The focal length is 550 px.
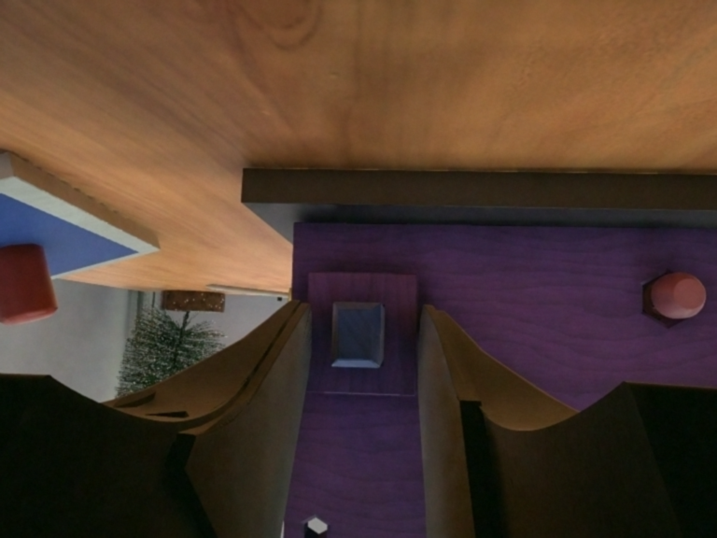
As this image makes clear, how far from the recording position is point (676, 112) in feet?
0.335

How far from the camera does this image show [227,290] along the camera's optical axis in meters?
0.576

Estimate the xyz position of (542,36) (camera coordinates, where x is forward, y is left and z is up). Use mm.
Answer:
(78, -26, 33)

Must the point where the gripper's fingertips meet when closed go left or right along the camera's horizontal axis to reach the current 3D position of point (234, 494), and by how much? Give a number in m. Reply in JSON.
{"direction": "left", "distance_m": 0.018}

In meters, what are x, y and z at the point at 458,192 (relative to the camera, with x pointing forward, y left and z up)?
(0.139, -0.026, 0.019)

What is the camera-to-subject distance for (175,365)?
27.32 inches

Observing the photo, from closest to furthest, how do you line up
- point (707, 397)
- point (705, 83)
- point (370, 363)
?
point (707, 397) → point (705, 83) → point (370, 363)

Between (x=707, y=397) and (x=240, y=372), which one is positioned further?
(x=240, y=372)

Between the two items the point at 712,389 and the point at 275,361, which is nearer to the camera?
the point at 712,389

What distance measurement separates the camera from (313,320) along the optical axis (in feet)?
0.492

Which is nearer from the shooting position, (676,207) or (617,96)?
(617,96)

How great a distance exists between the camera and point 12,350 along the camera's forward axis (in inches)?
22.77

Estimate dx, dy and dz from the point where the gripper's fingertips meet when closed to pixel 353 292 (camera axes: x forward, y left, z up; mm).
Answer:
(6, 2, 3)

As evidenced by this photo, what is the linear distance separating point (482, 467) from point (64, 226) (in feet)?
0.560

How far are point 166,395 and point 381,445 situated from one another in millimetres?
88

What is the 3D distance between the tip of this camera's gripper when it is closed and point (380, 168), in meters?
0.036

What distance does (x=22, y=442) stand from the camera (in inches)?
1.31

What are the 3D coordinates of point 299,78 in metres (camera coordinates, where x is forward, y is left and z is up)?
(0.094, 0.010, 0.033)

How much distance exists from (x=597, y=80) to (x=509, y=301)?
0.245ft

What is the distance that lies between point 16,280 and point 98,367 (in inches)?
24.27

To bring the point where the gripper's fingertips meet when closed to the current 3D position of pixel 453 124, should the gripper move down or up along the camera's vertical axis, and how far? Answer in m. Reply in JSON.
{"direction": "up", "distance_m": 0.039}

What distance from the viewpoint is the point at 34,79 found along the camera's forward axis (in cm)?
9.8

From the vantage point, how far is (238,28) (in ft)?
0.257

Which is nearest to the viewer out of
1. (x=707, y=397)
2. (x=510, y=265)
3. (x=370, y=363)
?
(x=707, y=397)

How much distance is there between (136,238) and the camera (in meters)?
0.234

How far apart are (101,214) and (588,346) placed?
0.168 metres

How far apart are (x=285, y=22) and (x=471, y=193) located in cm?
7.5
